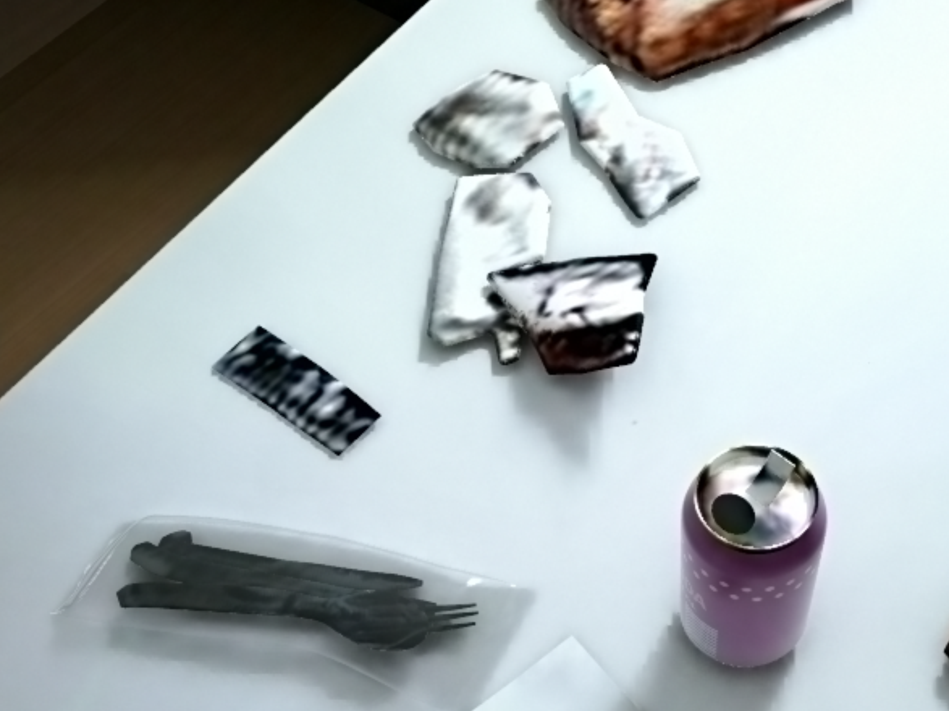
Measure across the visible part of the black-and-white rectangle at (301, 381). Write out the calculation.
Actual size ~ 3.9 cm
Opposite edges: (279, 415), (315, 363)
Apparent size = sqrt((315 - 279)**2 + (415 - 363)**2) = 63 px
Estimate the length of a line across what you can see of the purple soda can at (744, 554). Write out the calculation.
Actual size ~ 6.3 cm
Opposite edges: (680, 553), (821, 556)
Apparent size = sqrt((821 - 680)**2 + (556 - 553)**2) = 141 px
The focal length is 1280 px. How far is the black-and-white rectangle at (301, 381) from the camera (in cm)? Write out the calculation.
Distance from the camera = focal length * actual size / apparent size = 1280 * 3.9 / 63 = 79.2 cm
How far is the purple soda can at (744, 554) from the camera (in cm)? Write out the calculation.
Distance from the camera = focal length * actual size / apparent size = 1280 * 6.3 / 141 = 57.2 cm
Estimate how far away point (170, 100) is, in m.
1.999
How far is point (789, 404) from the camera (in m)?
0.733
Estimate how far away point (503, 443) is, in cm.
73.5
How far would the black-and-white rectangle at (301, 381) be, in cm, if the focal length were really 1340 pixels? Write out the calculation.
Distance from the camera = focal length * actual size / apparent size = 1340 * 3.9 / 63 = 83.0 cm
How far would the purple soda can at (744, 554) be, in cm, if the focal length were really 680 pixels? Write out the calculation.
Distance from the camera = focal length * actual size / apparent size = 680 * 6.3 / 141 = 30.4 cm
